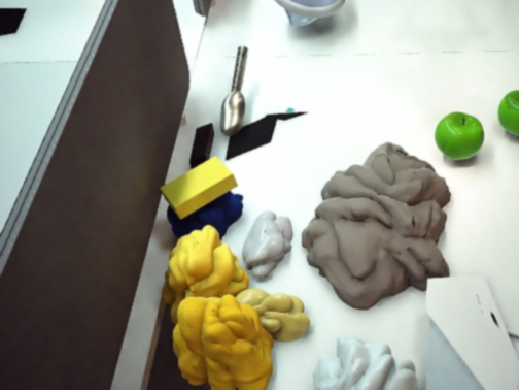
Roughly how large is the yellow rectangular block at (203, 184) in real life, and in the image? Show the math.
True size ≈ 10.3 cm
Edge pixels: (169, 204), (229, 169)
Apparent size = √((229 - 169)² + (204 - 169)²) = 69 px
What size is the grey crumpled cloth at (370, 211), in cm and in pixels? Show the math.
True size ≈ 21.8 cm
Edge pixels: (345, 170), (416, 288)
Apparent size = √((416 - 345)² + (288 - 170)²) = 138 px
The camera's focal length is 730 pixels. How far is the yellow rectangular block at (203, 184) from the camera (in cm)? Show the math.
Distance from the camera = focal length × true size / apparent size = 730 × 10.3 / 69 = 109.0 cm
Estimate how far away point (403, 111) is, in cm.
132.1
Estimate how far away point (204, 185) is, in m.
1.079
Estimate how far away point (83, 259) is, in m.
0.859
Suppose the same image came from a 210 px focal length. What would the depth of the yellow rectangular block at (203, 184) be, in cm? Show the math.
Distance from the camera = focal length × true size / apparent size = 210 × 10.3 / 69 = 31.3 cm
